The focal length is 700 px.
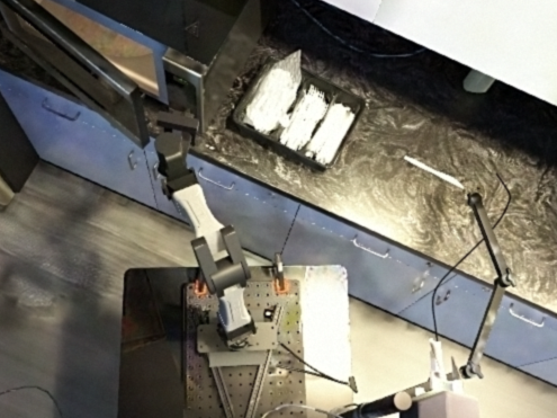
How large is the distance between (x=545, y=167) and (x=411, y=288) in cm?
58.0

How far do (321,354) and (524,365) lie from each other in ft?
3.539

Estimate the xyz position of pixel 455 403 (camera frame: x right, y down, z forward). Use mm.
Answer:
(278, 307, 1098)

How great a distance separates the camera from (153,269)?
1876mm

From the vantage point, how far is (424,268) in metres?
2.051

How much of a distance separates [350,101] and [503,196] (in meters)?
0.510

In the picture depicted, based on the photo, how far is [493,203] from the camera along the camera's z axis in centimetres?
195.8

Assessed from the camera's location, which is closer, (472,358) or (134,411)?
(472,358)

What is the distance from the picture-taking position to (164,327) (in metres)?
1.833

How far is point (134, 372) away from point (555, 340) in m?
1.274

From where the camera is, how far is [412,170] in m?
1.966

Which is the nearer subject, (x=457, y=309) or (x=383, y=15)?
(x=383, y=15)

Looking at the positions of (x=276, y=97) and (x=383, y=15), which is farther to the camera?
(x=276, y=97)

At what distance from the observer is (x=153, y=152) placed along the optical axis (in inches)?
83.40

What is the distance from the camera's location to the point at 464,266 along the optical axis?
1893 millimetres

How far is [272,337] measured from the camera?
1802mm

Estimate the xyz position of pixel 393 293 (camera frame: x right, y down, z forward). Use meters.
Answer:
(0.395, 0.291, 2.409)
